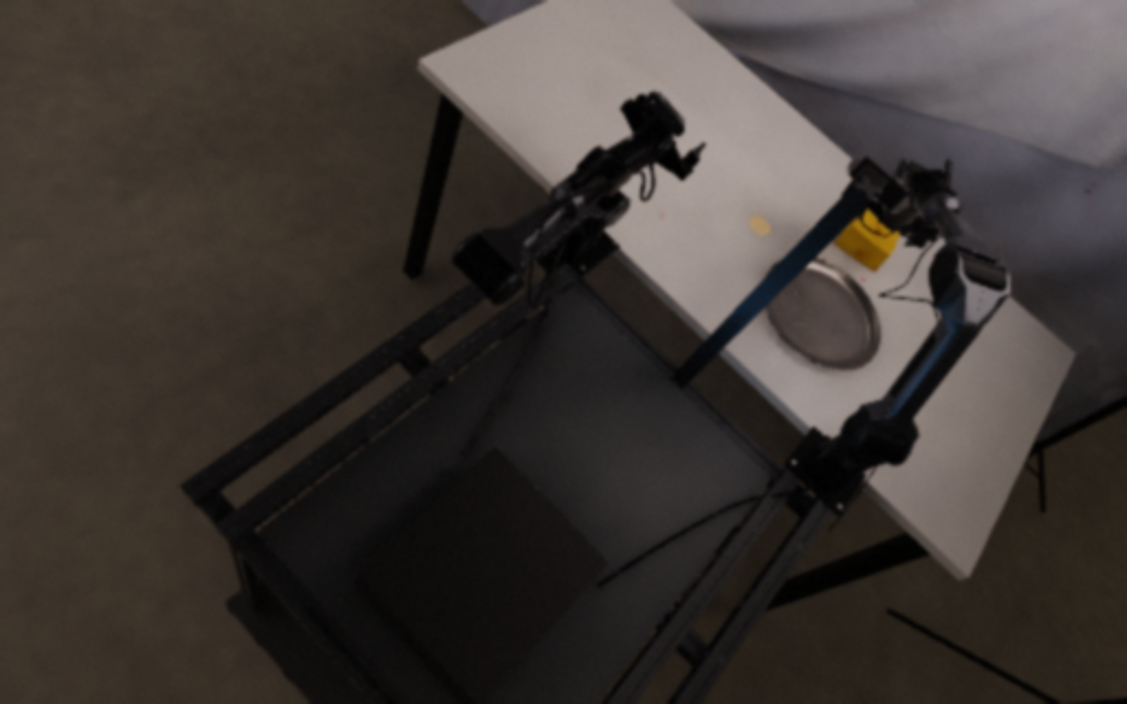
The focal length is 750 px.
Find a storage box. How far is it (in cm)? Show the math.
Position in the image: (516, 577)
Endpoints: (409, 647), (554, 506)
Size in the image = √((554 - 409)² + (647 - 506)²) = 202 px
Real size ≈ 26.5 cm
Depth = focal length · real size / size in the image = 750 · 26.5 / 202 = 98.4 cm
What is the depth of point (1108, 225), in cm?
175.1
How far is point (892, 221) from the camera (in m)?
1.408
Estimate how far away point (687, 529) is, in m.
1.190
